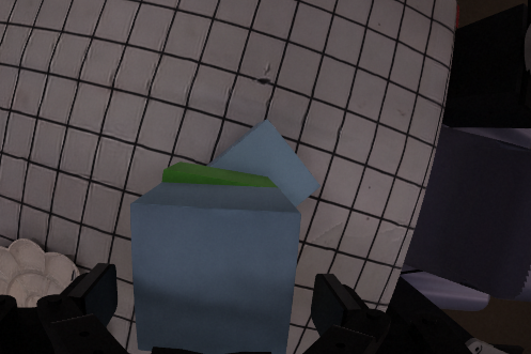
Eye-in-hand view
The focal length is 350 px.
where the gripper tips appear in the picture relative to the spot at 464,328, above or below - above
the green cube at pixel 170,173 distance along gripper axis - 2.5 inches
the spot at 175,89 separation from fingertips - 9.0 inches
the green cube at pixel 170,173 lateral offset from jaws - left by 1.1 inches
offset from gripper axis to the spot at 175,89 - left by 1.6 inches, up by 4.4 inches
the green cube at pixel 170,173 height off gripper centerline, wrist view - up by 1.7 inches
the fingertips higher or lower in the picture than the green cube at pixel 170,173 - lower
